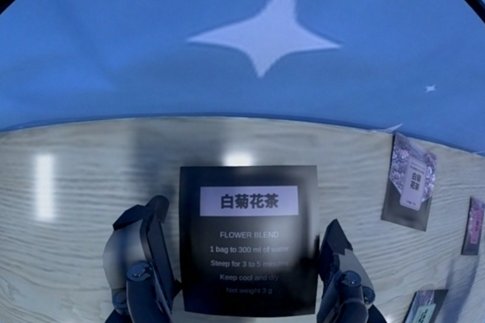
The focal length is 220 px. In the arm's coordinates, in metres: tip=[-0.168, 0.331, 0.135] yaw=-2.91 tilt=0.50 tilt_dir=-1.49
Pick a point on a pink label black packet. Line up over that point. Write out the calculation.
Pink label black packet: at (468, 249)
Spot straight below the gripper: (240, 218)
Error right in the image ~ 0.356 m
Error up in the image ~ -0.076 m
Image right, in the arm's axes = (cos(yaw), sin(yaw)) = (cos(-2.91), sin(-2.91)) = (-0.973, -0.230)
Image up, in the arm's axes = (-sin(yaw), cos(yaw)) = (0.230, -0.973)
Move = error right * image right + error up * image up = 0.356 * (-0.973, -0.230) + (-0.076) * (0.230, -0.973) = (-0.364, -0.008) m
Goal = tip + move = (-0.168, 0.331) + (-0.364, -0.008) = (-0.532, 0.323) m
Distance to move = sqrt((-0.364)**2 + (-0.008)**2) = 0.364 m
Lined up to begin with (within 0.02 m)? 0.364 >= 0.02, so no
